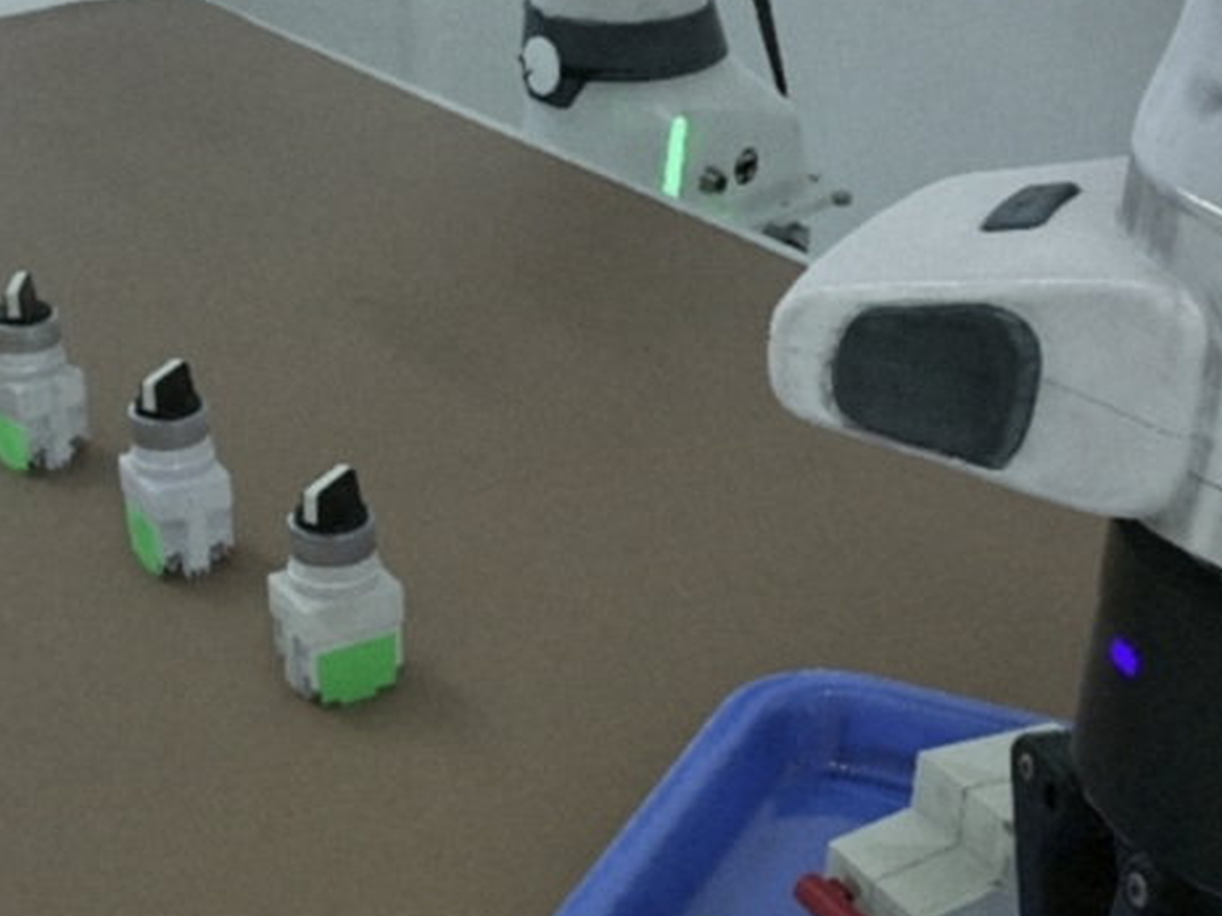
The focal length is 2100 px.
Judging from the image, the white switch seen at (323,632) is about 2.9 in long.
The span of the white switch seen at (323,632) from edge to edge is 1.6 in.
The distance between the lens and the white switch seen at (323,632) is 25.7 in.
